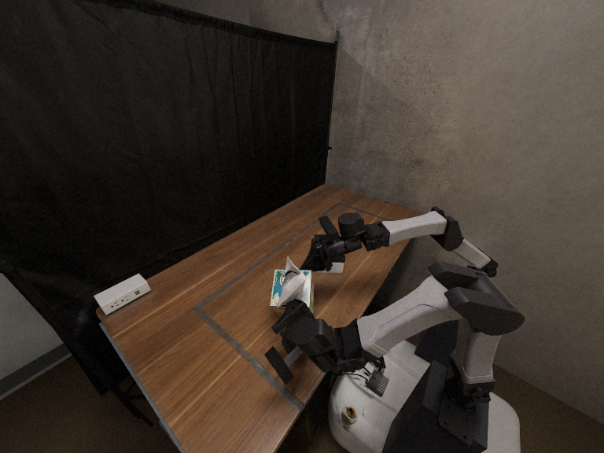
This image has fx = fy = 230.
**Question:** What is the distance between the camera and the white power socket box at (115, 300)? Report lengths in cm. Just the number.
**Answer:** 76.9

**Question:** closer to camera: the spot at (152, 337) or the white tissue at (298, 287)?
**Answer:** white tissue at (298, 287)

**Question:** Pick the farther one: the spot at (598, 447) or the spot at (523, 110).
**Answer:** spot at (598, 447)

